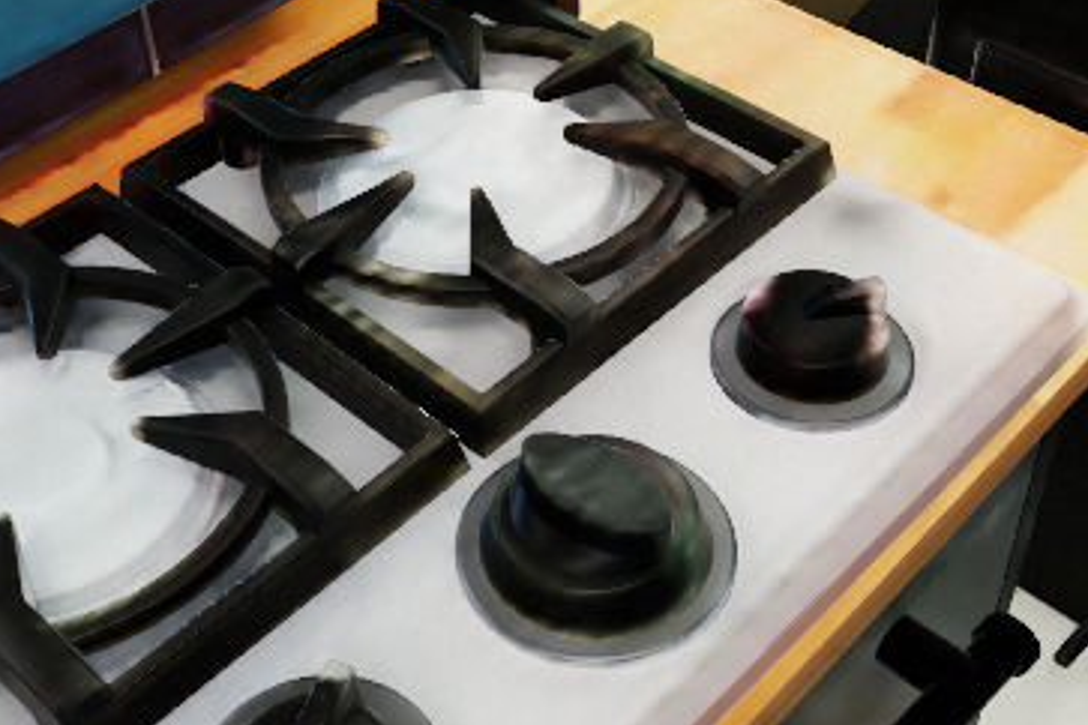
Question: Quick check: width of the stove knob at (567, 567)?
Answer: about 48mm

